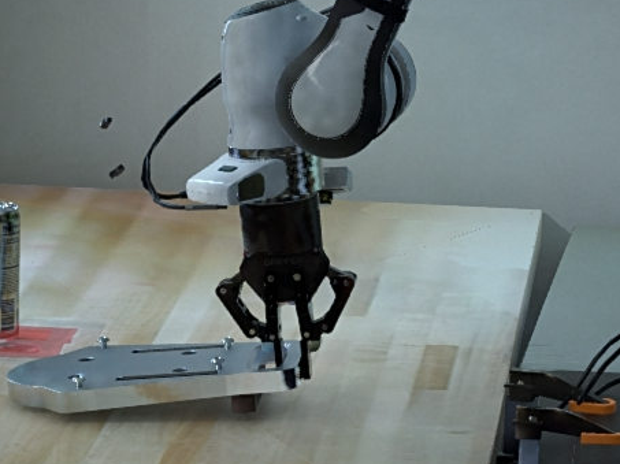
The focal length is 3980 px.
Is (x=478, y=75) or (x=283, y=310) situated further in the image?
(x=478, y=75)

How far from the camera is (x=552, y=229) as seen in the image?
471.9 centimetres

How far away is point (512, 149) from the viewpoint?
4.706 meters

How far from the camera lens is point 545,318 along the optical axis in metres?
4.207

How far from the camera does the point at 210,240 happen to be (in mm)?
4495

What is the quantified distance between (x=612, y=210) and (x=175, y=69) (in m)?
0.544

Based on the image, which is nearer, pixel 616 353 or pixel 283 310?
pixel 616 353

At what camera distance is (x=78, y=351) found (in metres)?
3.851

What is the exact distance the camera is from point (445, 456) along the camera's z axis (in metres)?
3.607

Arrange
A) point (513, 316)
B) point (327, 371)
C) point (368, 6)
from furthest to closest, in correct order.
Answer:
point (513, 316)
point (327, 371)
point (368, 6)

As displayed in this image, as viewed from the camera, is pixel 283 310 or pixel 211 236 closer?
pixel 283 310

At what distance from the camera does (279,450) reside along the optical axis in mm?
3611

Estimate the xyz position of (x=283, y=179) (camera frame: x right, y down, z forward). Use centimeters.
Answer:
(-2.4, -4.8, 367.6)

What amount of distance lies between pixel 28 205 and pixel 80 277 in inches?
14.96

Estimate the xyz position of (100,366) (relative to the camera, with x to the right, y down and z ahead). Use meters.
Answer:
(-0.198, 0.127, 3.779)

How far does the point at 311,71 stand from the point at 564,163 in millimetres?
1178

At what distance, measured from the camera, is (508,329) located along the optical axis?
410.5cm

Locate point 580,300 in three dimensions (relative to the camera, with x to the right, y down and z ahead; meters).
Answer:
(0.293, 0.074, 4.294)

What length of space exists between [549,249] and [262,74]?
3.695ft

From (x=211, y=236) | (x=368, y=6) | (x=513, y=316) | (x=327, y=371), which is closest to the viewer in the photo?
(x=368, y=6)

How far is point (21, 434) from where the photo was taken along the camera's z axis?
3.645 m

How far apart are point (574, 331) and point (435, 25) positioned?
25.70 inches

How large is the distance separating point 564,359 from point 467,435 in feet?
1.219
